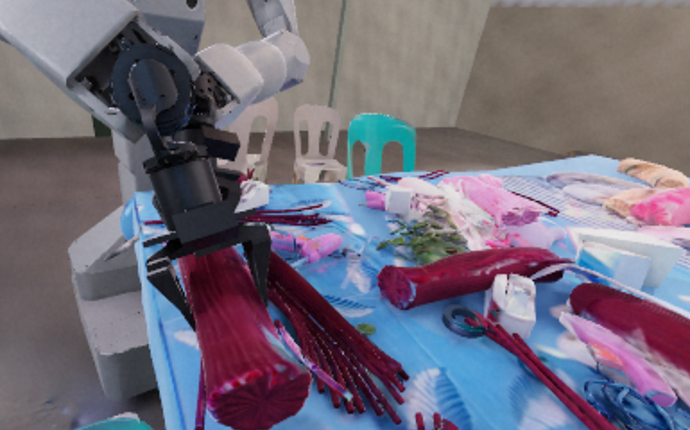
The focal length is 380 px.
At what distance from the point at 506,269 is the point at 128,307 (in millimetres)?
1090

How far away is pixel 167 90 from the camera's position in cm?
30.9

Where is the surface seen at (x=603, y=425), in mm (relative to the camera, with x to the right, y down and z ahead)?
(253, 213, 383)

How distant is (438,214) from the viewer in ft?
2.603

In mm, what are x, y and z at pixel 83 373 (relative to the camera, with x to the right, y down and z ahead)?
(-883, 535, 1114)

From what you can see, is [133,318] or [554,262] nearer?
[554,262]

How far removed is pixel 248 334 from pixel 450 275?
1.110 feet

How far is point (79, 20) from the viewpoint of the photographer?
1.028 feet

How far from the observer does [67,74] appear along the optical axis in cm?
30.2

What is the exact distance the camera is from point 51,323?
4.233ft

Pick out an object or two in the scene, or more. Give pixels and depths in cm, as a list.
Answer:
- teal chair [404, 133]: 189.2 cm
- white box [624, 242]: 71.2 cm
- blue cord [671, 429]: 41.0 cm

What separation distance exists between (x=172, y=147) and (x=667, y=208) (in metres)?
1.192

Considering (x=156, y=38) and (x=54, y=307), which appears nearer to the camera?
(x=156, y=38)

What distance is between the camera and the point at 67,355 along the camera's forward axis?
116.8cm

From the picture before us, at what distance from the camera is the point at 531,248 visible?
673 millimetres

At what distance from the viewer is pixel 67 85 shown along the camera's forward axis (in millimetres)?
305

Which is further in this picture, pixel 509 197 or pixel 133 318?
pixel 133 318

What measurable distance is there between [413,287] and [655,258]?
1.598 feet
